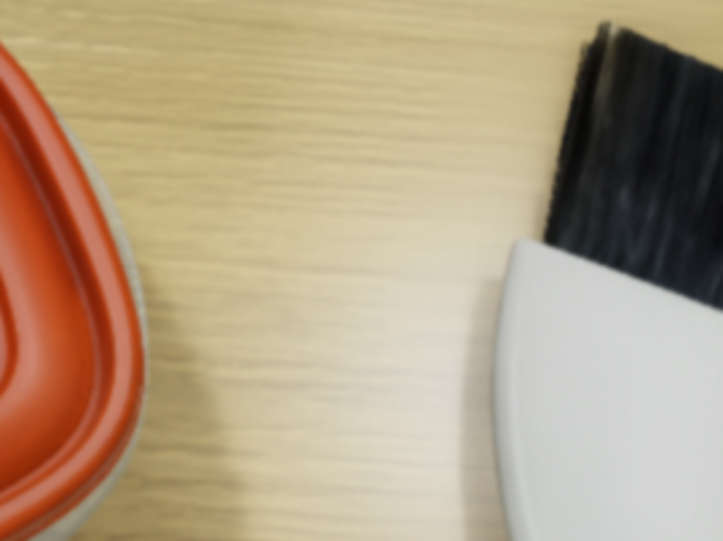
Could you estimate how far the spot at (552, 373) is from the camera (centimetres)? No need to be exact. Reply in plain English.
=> It's about 44 cm away.
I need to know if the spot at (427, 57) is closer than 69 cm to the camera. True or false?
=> true
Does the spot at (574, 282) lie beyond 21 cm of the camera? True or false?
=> true
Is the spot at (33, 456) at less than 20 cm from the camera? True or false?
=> false
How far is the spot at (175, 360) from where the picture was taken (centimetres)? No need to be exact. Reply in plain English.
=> Looks like 46 cm.
